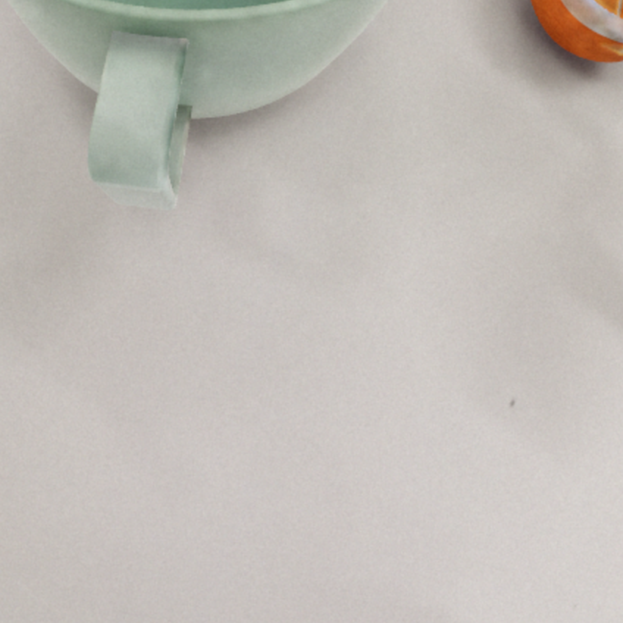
(1) From the camera, how far is point <384, 246>?
Solution: 19.8 centimetres.
(2) the camera and point <394, 516> less than 9 centimetres apart?
Solution: Nope.
(3) Estimate, in the real 3D scene, the distance from point <334, 106> to point <394, 516>.
Solution: 14.0 centimetres.
(4) How far off is point <332, 115> from point <541, 291>?
Solution: 9.7 centimetres.
(5) Estimate depth: point <334, 106>.
Solution: 19.5 centimetres.
(6) What's the distance to point <332, 115> from the camera position?
Solution: 19.5 centimetres.
(7) What's the depth of point <517, 118> in this frame?
Solution: 20.8 centimetres.
